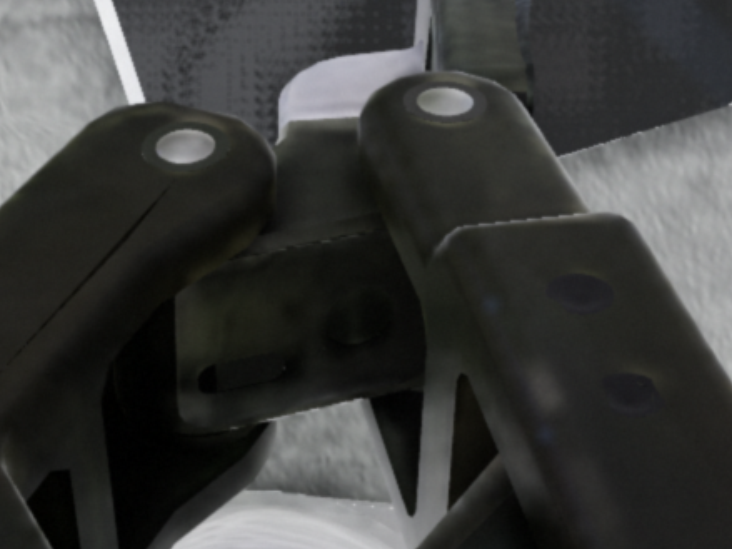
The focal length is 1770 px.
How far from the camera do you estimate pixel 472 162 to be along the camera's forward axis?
0.118m

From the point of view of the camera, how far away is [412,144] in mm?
120

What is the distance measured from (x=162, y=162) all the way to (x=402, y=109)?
0.018m

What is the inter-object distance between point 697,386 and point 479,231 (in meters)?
0.018

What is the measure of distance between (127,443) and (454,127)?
0.033 m

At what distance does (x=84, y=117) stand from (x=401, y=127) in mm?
206

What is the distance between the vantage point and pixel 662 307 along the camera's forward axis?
97 mm

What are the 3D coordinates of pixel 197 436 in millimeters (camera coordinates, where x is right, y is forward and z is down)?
(-12, 127, 12)

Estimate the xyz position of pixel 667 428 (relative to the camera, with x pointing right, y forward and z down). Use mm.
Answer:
(15, 89, 8)

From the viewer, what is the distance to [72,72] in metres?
0.318

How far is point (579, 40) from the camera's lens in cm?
29.3

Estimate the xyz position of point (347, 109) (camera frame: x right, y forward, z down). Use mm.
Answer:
(-1, 135, -13)

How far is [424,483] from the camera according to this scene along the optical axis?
11.6 centimetres

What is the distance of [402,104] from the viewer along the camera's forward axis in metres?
0.125

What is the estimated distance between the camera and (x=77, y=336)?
4.08 inches

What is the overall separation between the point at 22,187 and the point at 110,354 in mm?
15

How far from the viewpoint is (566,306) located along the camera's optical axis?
0.098m
